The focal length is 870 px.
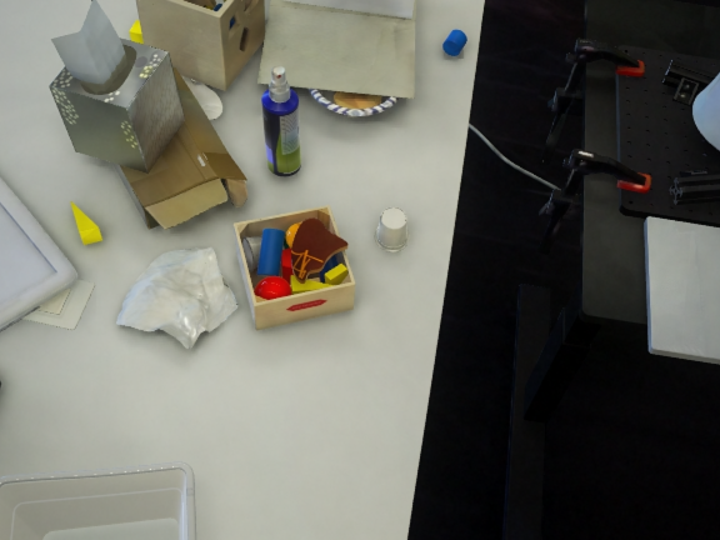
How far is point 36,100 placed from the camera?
1328mm

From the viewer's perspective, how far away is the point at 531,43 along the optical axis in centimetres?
258.5

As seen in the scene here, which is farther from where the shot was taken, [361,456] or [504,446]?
[504,446]

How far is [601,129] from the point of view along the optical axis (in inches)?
45.75

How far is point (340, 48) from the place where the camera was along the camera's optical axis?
1.38 meters

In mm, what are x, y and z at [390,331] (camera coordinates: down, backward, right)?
(81, -1138, 40)

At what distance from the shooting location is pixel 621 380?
6.445 feet

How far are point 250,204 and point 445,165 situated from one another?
0.980 feet

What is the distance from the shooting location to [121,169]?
1199mm

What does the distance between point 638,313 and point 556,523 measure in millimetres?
906

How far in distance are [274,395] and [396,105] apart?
53.2 centimetres

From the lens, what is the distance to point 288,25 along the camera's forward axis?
4.584ft

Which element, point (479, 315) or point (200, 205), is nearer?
point (200, 205)

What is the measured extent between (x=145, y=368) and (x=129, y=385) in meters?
0.03

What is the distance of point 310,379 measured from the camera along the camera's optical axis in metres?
1.09

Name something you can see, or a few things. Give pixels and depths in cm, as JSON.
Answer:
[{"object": "toy steak", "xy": [306, 248], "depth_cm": 111.5}, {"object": "blue cylinder", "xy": [275, 238], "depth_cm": 112.7}, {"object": "crumpled white sheet", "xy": [204, 291], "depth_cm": 115.5}, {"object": "brown cardboard box", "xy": [159, 190], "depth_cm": 118.0}]

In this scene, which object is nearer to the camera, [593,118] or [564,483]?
[593,118]

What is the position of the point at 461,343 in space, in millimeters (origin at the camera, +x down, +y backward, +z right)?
(169, -1996, 236)
